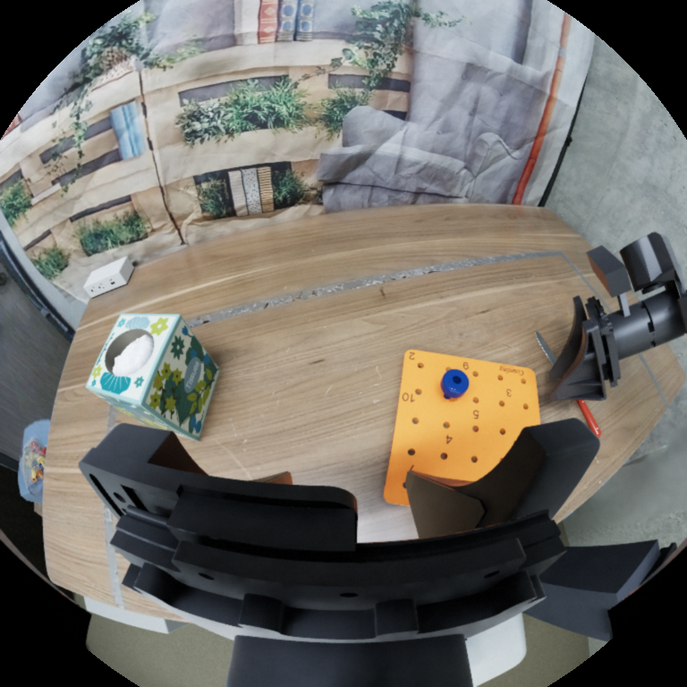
* **the point at (x=327, y=363) camera distance:** 378mm
* **depth to the point at (x=393, y=67):** 342mm
* **which farther the blue peg toy seen at (x=453, y=381) vs the white box seen at (x=106, y=275):** the white box
* **further back: the tissue box seen at (x=144, y=367) or the point at (x=387, y=261):** the point at (x=387, y=261)
